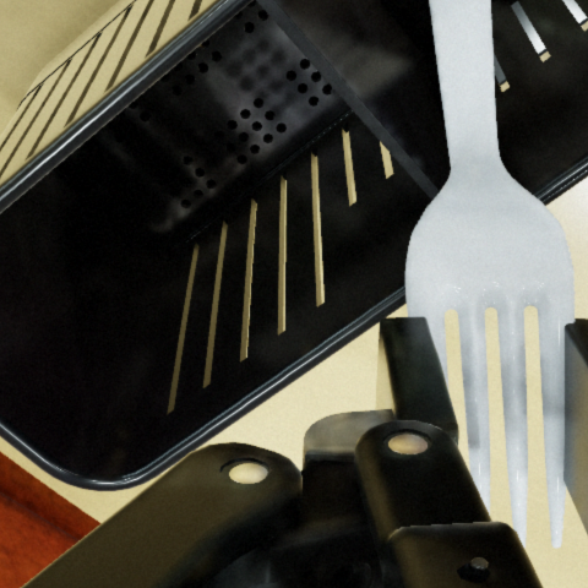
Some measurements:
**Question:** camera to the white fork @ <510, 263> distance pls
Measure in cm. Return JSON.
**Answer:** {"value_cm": 16.6}

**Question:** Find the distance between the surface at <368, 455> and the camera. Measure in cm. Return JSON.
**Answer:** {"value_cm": 12.2}

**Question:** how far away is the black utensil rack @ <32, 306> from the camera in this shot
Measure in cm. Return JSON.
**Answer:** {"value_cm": 24.4}

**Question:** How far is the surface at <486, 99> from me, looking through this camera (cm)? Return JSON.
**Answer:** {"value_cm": 19.0}

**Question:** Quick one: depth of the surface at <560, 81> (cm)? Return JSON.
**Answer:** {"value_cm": 21.0}

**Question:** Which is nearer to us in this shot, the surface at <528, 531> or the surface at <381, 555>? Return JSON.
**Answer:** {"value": "surface at <381, 555>"}

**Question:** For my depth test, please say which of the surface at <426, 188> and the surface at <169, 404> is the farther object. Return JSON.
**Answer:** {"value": "surface at <169, 404>"}

